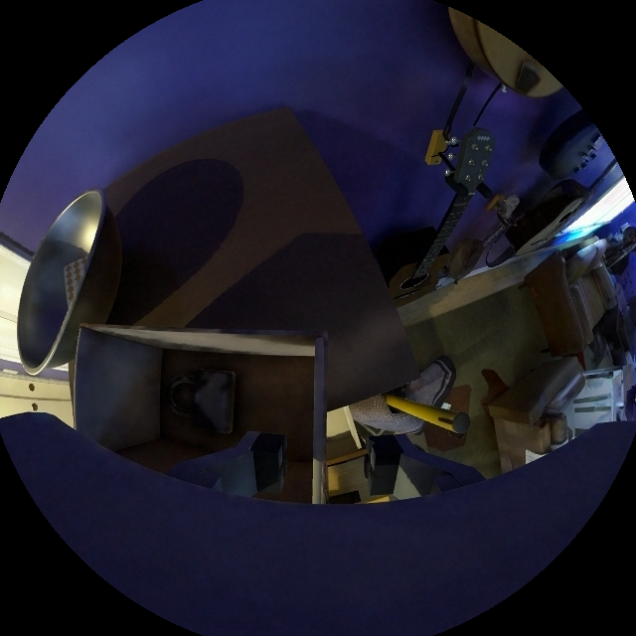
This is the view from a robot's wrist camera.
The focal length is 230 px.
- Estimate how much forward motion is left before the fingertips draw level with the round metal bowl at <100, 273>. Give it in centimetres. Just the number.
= 3.5
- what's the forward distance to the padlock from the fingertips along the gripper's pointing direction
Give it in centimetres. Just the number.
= 5.9
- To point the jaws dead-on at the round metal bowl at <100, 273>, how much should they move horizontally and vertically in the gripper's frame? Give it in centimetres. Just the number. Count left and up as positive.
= (+17.5, +8.8)
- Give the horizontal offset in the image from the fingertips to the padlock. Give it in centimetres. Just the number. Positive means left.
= +7.4
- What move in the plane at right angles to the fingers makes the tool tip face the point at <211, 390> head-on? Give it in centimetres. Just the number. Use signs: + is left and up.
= (+7.9, +0.4)
